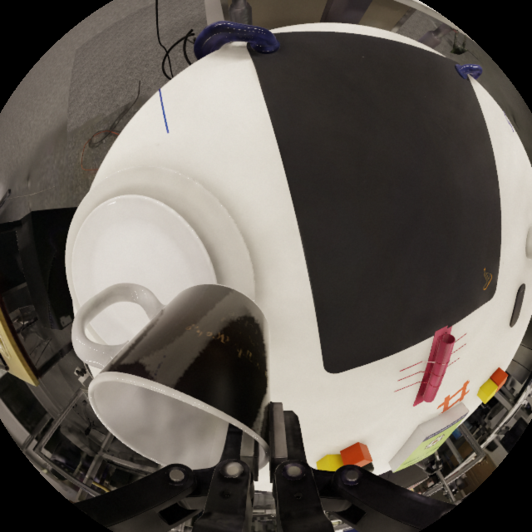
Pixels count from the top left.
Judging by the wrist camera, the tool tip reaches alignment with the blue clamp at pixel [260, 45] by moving up.
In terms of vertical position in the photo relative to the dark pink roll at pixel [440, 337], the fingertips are further down.
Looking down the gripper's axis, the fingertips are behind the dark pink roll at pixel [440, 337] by 0.143 m.
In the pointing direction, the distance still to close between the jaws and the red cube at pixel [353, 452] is 0.187 m.
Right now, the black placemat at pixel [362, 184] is 0.208 m from the gripper tips.
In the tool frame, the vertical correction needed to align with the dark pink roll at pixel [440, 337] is 0.045 m down.
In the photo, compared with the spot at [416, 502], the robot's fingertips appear higher.
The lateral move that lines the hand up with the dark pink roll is 0.272 m right.
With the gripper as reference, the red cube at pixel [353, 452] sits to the right.
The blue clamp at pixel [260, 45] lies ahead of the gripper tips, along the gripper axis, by 0.064 m.
